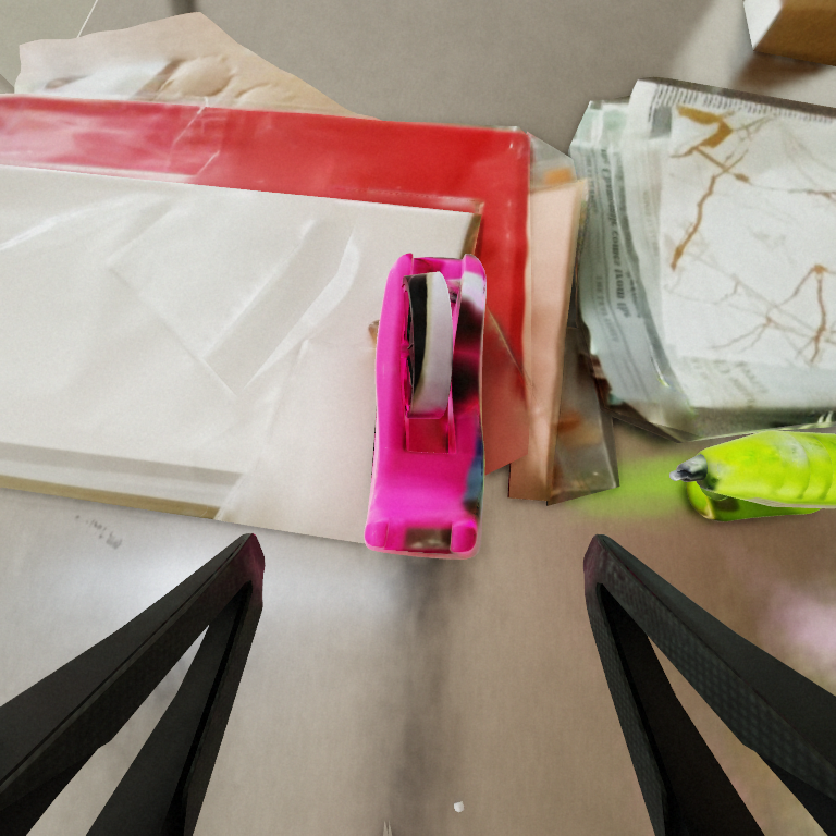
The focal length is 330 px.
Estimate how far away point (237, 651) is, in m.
0.08
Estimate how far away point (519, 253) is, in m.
0.32
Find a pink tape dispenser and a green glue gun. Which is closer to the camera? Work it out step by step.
Pink tape dispenser: pixel (416, 512), depth ≈ 18.5 cm
Green glue gun: pixel (790, 481), depth ≈ 16.2 cm
Compare the depths: 16.2 < 18.5
Closer to the camera: green glue gun
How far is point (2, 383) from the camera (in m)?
0.29
